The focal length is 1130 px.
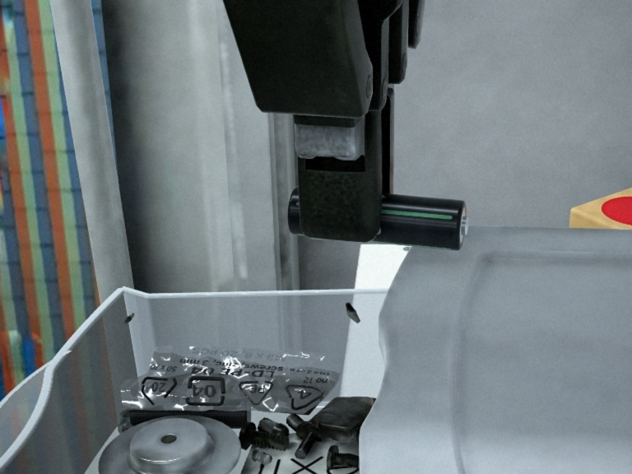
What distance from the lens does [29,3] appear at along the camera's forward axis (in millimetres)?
1206

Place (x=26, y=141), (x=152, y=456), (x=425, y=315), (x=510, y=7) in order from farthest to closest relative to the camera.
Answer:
(x=510, y=7), (x=26, y=141), (x=152, y=456), (x=425, y=315)

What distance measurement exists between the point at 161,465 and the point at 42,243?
100.6 centimetres

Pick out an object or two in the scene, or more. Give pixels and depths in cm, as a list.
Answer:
- battery [452, 226]: 30.7 cm
- sachet [169, 376]: 37.9 cm
- loose screws [272, 439]: 36.2 cm
- fastener [346, 459]: 35.0 cm

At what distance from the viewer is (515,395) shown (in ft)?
0.933

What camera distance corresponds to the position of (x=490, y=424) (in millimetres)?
273

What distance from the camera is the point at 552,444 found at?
0.265 m

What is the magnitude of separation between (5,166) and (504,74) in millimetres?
605

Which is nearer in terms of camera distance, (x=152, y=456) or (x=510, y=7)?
(x=152, y=456)

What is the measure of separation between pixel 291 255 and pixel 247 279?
0.241 ft

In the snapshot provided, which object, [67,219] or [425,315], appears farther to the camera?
[67,219]

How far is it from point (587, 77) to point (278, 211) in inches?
16.23

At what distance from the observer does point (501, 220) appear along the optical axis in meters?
1.466

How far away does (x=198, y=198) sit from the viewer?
1.349 meters

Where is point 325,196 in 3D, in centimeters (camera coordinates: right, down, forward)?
(0.3, -1.1, 30.7)

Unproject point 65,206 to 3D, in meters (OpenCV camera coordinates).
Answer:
(-0.287, -0.034, 1.289)

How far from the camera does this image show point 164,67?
128.2 centimetres

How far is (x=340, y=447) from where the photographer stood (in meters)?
0.362
